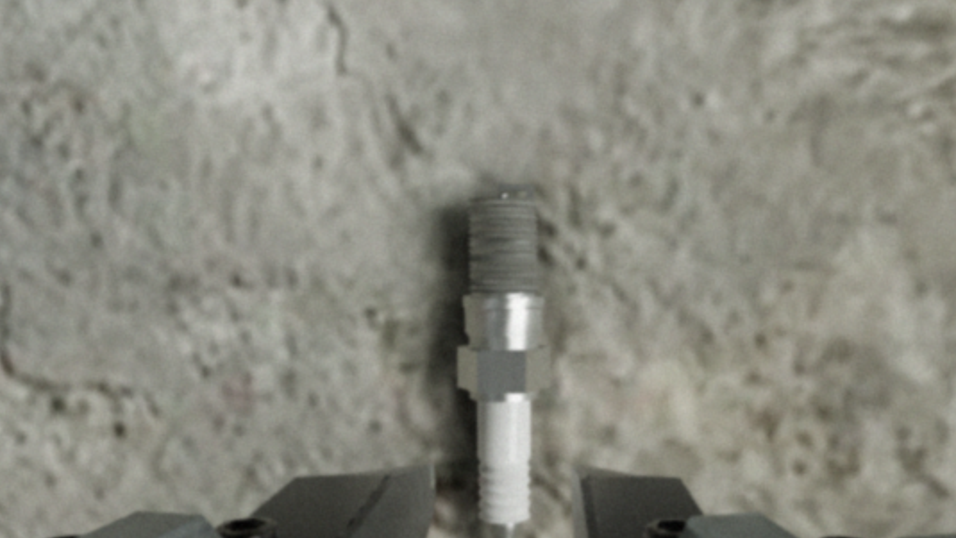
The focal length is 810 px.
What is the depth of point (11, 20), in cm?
16.5
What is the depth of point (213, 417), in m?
0.17
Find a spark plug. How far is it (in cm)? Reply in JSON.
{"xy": [513, 354], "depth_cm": 15.2}
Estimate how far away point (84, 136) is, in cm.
16.6
